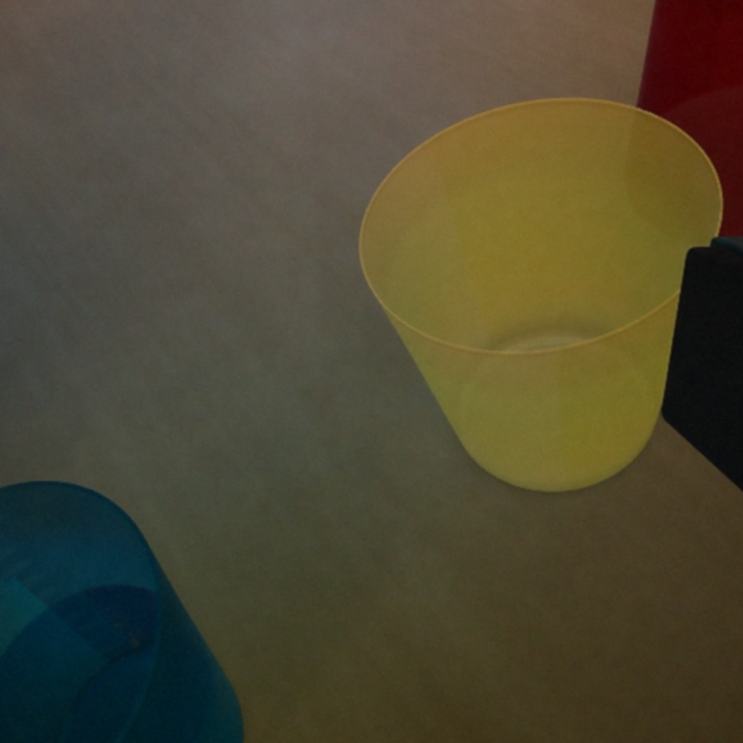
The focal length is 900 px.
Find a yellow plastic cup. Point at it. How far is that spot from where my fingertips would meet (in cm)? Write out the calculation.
Where the fingertips would meet: pixel (234, 347), depth: about 9.6 cm
Yellow plastic cup: pixel (580, 226), depth: about 24.2 cm
Forward = object depth - fingertip depth = 24.2 - 9.6 = 14.6 cm
Right of the fingertips: about 9.2 cm
Down from the fingertips: about -4.1 cm
Distance = sqrt(forward^2 + right^2 + down^2) = sqrt(14.6^2 + 9.2^2 + (-4.1)^2) = 17.7 cm
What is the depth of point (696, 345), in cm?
9.1
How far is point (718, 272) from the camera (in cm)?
8.6
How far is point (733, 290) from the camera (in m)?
0.084
